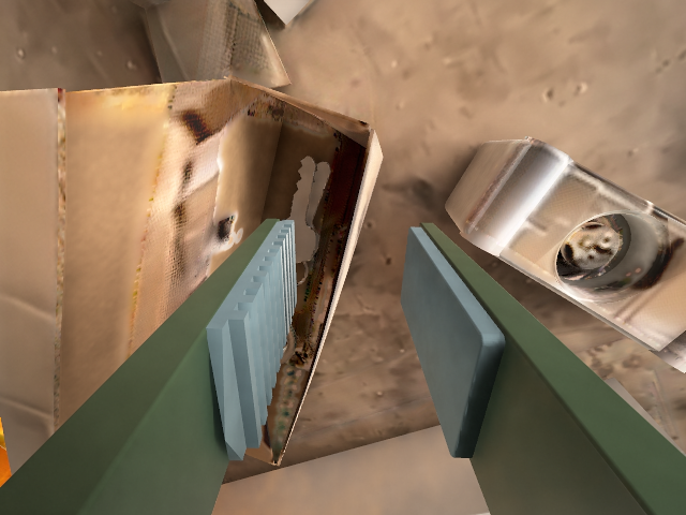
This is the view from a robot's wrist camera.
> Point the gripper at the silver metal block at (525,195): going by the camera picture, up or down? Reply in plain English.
In the camera picture, the jaws need to travel toward the silver metal block by going up.
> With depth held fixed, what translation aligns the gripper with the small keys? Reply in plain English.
Aligning the claw with the small keys in the gripper frame takes 1.6 centimetres left and 0.2 centimetres up.
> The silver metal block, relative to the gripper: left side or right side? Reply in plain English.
Horizontally, the silver metal block is offset from the gripper to the right.
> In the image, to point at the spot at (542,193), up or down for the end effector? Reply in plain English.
To line up on the spot at (542,193), the camera view shows the gripper should go up.
